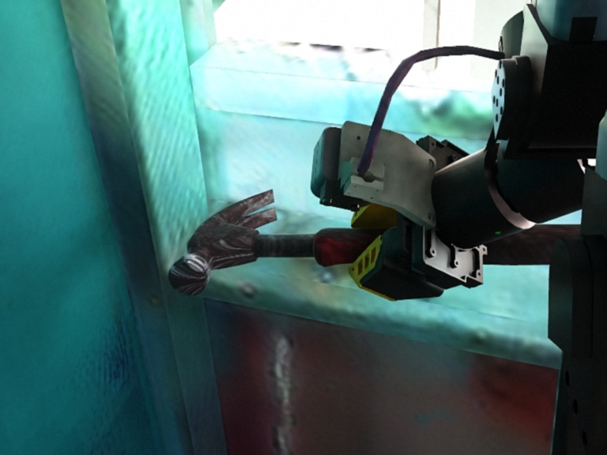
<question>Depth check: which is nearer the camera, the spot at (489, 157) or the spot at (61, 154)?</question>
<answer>spot at (489, 157)</answer>
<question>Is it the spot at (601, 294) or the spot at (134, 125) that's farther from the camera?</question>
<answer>spot at (134, 125)</answer>
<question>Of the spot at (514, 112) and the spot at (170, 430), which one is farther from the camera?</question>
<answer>spot at (170, 430)</answer>
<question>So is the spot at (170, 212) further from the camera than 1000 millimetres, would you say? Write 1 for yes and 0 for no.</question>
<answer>0</answer>
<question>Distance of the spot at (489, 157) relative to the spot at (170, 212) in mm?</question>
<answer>360</answer>
